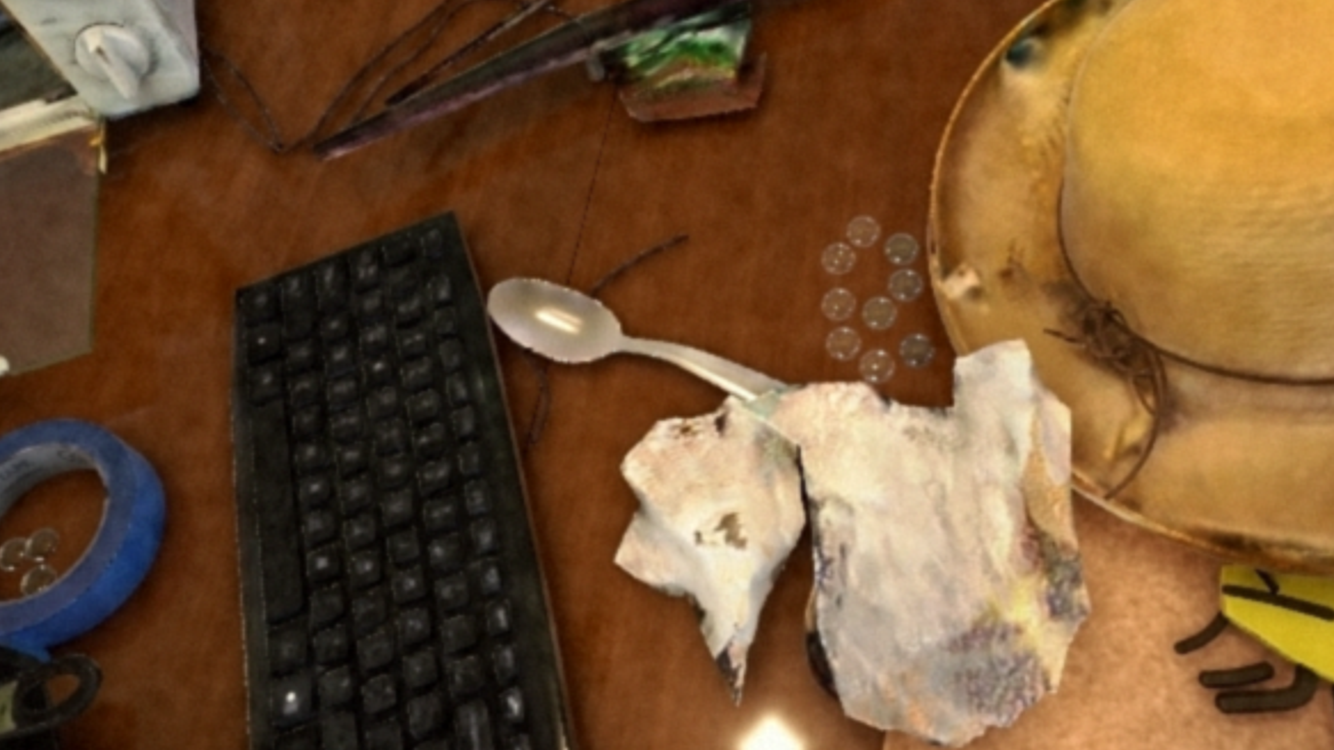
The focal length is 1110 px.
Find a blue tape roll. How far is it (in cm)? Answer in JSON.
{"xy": [49, 600], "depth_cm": 49.6}
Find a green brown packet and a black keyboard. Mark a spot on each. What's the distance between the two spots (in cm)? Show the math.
Green brown packet: at (667, 90), depth ≈ 60.7 cm
Black keyboard: at (364, 394), depth ≈ 53.8 cm
Difference in the image plane ≈ 21.9 cm
Depth difference = 60.7 - 53.8 = 6.9 cm
Distance = sqrt(difference in the image plane^2 + depth difference^2) = sqrt(21.9^2 + 6.9^2) = 23.0 cm
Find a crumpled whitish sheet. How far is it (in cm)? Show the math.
Pixel: (900, 549)
Edge pixels: (902, 405), (1012, 719)
Span in the image = sqrt((1012 - 902)^2 + (719 - 405)^2) = 333 px
Physical span ≈ 14.0 cm
Distance = focal length * physical span / span in the image = 1110 * 14.0 / 333 = 46.7 cm
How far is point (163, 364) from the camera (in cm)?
58.4
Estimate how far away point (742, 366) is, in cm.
52.3
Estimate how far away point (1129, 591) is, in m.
0.461
